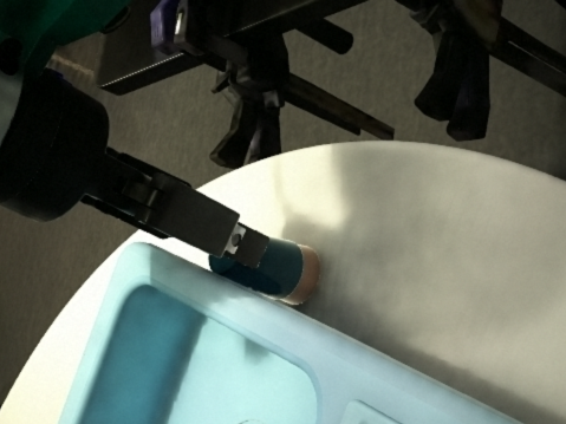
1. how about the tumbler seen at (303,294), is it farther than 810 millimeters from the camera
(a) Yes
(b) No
b
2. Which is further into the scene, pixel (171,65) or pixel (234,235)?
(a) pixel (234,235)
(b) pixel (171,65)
b
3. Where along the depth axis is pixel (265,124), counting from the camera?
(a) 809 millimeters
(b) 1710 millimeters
a
